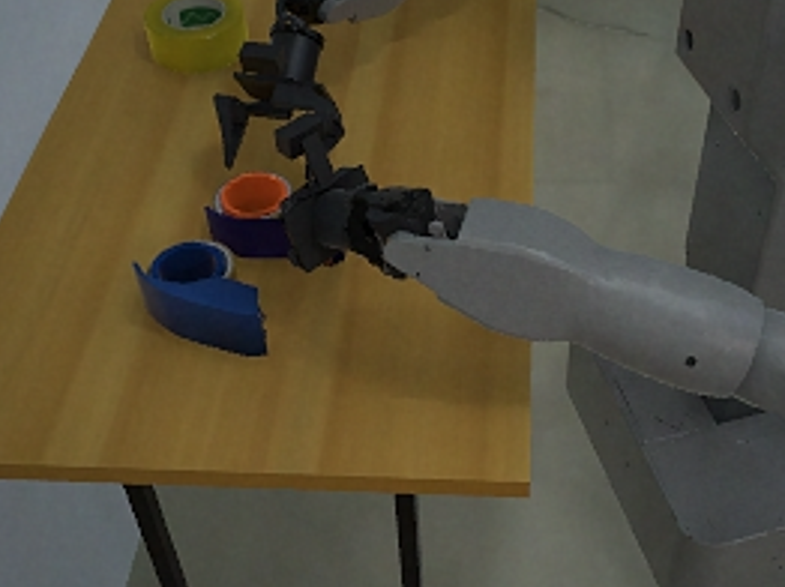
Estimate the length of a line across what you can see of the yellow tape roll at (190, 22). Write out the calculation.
Real size ≈ 12.6 cm
Opposite edges: (147, 38), (244, 22)
Size in pixels = sqrt((244 - 147)^2 + (38 - 22)^2) = 98 px
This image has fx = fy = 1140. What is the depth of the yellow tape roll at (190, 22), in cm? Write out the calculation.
Depth = focal length * real size / size in pixels = 1140 * 12.6 / 98 = 146.6 cm
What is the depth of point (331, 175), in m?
1.082
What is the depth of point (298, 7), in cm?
128.3
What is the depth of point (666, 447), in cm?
164.1
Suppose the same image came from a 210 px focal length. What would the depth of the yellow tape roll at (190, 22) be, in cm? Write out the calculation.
Depth = focal length * real size / size in pixels = 210 * 12.6 / 98 = 27.0 cm
